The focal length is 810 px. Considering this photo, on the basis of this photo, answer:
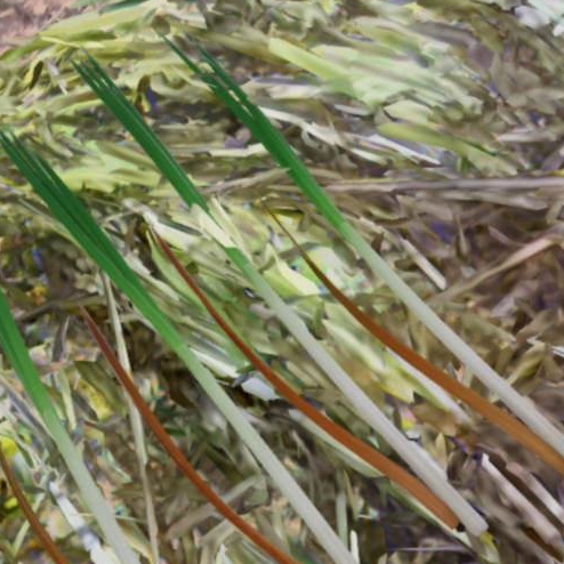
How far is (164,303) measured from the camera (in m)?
0.557

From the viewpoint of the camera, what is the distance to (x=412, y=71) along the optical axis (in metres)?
0.555

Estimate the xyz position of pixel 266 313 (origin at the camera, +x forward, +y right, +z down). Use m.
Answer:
(0.509, -0.010, 0.020)

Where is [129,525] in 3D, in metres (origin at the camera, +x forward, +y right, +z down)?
(0.480, -0.092, 0.147)

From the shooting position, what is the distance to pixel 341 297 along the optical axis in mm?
477

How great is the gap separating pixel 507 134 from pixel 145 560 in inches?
13.62

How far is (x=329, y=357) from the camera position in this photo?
0.448 meters

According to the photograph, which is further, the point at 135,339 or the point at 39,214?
the point at 39,214

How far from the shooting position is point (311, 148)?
567 millimetres

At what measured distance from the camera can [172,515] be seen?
479 millimetres

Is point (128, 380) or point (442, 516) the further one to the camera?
point (128, 380)

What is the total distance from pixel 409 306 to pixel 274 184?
14.7cm

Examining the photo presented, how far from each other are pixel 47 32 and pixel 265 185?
327 millimetres

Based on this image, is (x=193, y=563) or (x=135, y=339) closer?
(x=193, y=563)

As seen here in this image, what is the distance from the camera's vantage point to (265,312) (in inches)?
20.02

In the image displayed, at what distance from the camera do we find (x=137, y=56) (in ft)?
2.169

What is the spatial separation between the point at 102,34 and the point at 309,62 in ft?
0.736
